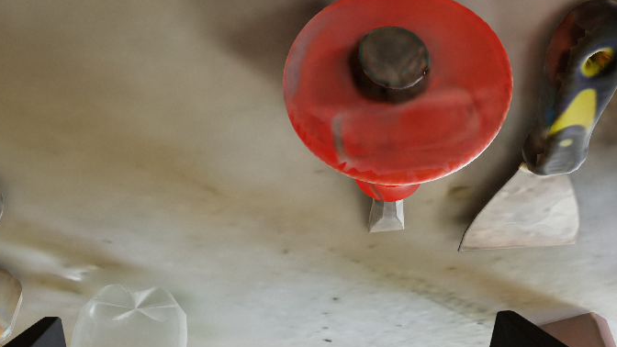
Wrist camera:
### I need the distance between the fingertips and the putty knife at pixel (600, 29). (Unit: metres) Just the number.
0.171

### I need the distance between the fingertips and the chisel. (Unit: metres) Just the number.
0.101

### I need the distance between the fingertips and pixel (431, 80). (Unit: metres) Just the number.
0.102

